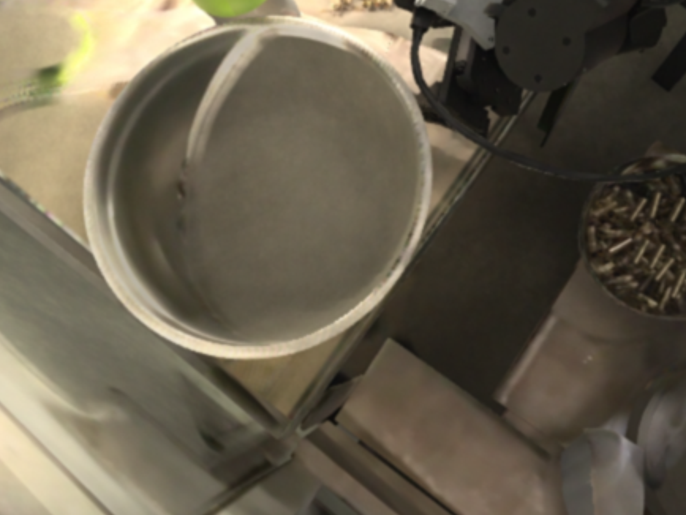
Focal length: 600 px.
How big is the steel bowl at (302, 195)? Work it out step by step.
True size ~ 25.8 cm
Edges: (83, 187), (431, 187)
Size in pixels = 431 - 83 = 348 px
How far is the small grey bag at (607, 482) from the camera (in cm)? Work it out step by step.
True size ~ 8.1 cm
Edges: (563, 482), (642, 482)
Size in pixels = 642 - 563 = 79 px
Distance from the camera = focal length * true size / size in pixels = 600 * 8.1 / 79 = 61.5 cm
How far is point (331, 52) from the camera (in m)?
0.48
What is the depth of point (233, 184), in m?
0.56
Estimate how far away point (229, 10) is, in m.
0.47
